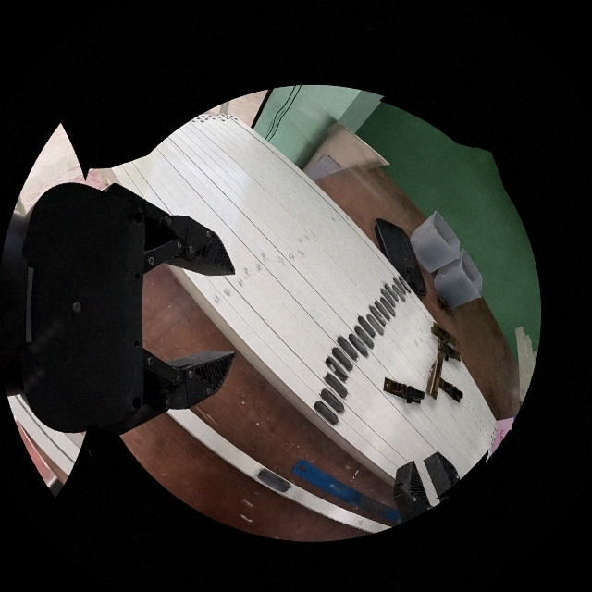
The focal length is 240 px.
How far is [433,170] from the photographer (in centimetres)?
122.8

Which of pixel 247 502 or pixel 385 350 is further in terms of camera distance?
pixel 385 350

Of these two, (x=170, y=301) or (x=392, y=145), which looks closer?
(x=170, y=301)

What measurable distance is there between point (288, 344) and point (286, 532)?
0.273 m

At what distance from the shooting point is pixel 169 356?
259 millimetres

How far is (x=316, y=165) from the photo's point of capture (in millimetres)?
858

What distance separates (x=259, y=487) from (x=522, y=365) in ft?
4.829

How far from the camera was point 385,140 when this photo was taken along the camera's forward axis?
50.90 inches

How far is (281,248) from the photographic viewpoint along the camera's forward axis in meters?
0.359

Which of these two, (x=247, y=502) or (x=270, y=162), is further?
(x=270, y=162)

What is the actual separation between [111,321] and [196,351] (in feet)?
0.771

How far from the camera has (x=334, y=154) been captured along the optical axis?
30.94 inches

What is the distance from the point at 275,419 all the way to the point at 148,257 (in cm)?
26.6

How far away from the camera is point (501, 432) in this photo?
1.560 feet

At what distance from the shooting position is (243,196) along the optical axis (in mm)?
370

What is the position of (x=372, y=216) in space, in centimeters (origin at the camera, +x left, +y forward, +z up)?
(-21.3, 62.0, 22.1)

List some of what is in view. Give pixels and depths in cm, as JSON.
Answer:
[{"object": "long white metal profile", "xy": [241, 335], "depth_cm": 27.4}, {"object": "blue saw blade", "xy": [335, 490], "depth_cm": 26.6}]

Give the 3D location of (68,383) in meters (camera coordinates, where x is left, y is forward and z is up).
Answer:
(0.062, 0.041, -0.024)
